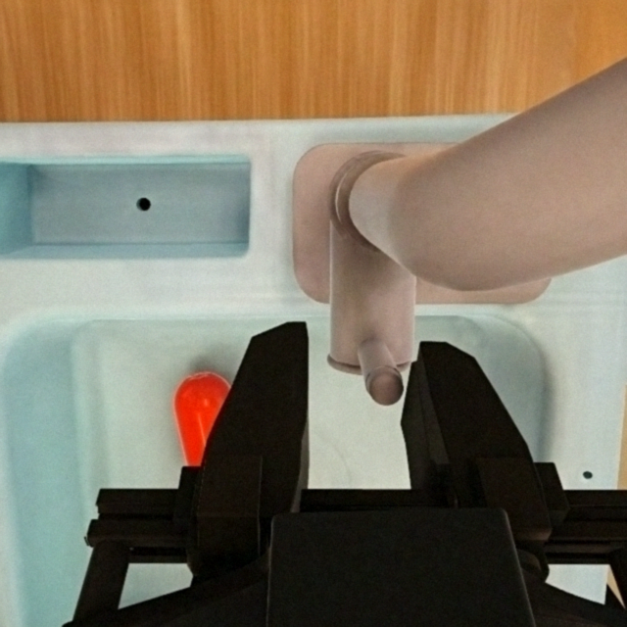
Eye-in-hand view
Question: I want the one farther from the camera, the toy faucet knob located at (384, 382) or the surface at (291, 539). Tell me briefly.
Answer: The toy faucet knob located at (384, 382) is the farther one.

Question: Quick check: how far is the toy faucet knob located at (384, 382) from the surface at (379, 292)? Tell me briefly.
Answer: That's roughly 0.036 m.

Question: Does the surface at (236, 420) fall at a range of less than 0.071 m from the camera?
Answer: no

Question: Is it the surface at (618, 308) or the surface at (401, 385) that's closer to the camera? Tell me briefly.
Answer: The surface at (401, 385) is nearer the lens.

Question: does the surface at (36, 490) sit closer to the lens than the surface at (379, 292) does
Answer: no

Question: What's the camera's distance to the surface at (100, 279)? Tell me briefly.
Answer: Roughly 0.227 m from the viewpoint.

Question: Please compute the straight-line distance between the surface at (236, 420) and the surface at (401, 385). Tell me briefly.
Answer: roughly 0.044 m

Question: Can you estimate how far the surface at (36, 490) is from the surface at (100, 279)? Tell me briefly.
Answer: roughly 0.100 m

